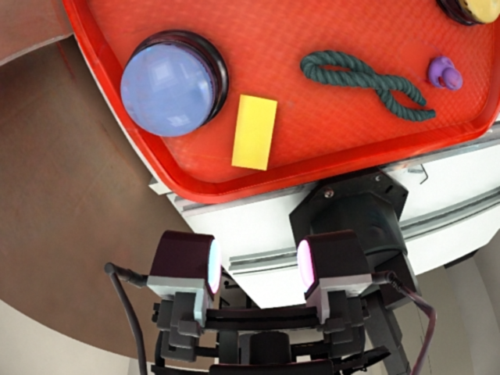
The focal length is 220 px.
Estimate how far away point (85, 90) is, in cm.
16.4
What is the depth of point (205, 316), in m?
0.08
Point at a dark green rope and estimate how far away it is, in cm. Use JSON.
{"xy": [365, 77], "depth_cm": 13.5}
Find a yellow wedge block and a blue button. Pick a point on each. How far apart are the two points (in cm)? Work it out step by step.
Yellow wedge block: at (255, 151), depth ≈ 18.7 cm
Blue button: at (187, 84), depth ≈ 12.9 cm
Gap in the image plane ≈ 5.8 cm
Depth gap = 18.7 - 12.9 = 5.8 cm
Straight-line distance = √(gap in the image plane² + depth gap²) = √(5.8² + 5.8²) = 8.2 cm
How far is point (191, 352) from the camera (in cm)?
7.1
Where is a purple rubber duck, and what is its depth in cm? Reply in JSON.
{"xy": [440, 69], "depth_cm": 12.1}
